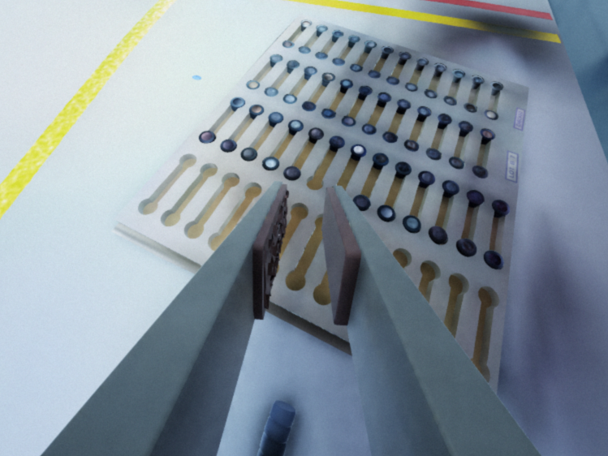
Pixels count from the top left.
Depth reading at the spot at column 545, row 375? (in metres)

0.11

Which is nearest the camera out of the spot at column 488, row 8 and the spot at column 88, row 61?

spot at column 88, row 61

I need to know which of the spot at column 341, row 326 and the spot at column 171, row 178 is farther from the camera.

spot at column 171, row 178

